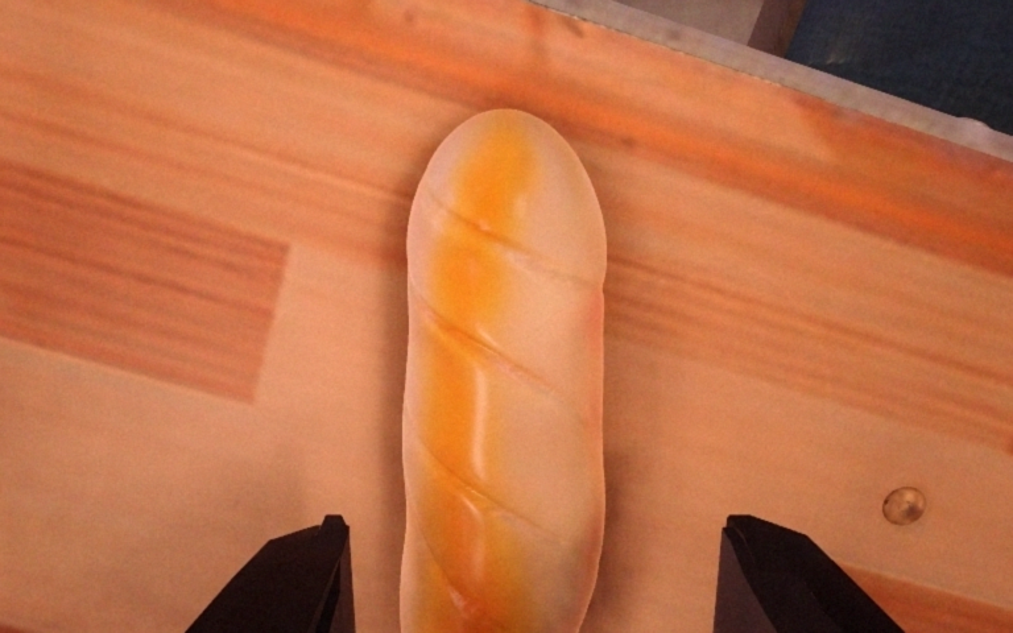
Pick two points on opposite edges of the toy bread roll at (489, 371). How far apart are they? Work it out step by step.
Physical span ≈ 3.0 cm
Edges: (406, 370), (602, 373)
Apparent span = √((602 - 406)² + (373 - 370)²) = 196 px
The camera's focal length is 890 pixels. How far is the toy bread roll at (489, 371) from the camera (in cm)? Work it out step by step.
Distance from the camera = focal length × physical span / apparent span = 890 × 3.0 / 196 = 13.6 cm
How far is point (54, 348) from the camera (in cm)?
15.2
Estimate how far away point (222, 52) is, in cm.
13.7
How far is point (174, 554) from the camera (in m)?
0.165
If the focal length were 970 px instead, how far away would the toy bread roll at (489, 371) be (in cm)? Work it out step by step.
Distance from the camera = focal length × physical span / apparent span = 970 × 3.0 / 196 = 14.8 cm
